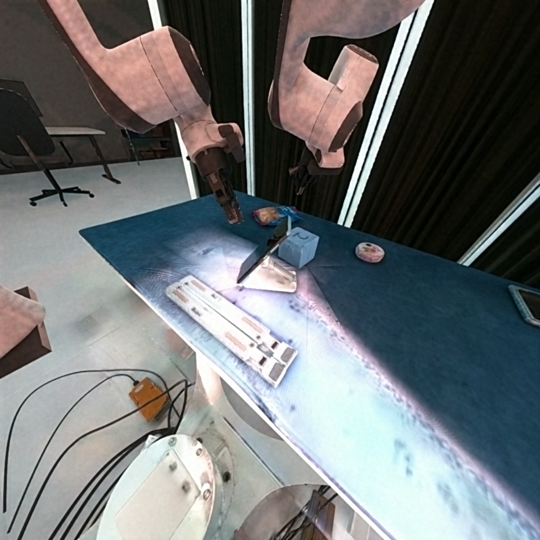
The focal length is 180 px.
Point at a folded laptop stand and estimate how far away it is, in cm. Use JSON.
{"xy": [232, 326], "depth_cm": 30.1}
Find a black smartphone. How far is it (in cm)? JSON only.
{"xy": [281, 229], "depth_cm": 32.3}
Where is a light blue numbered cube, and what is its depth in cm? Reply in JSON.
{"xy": [293, 251], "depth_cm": 43.4}
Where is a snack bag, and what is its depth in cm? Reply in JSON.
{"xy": [273, 214], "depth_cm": 61.6}
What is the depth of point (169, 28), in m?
0.27
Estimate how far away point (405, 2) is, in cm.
14.8
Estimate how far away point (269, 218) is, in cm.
60.8
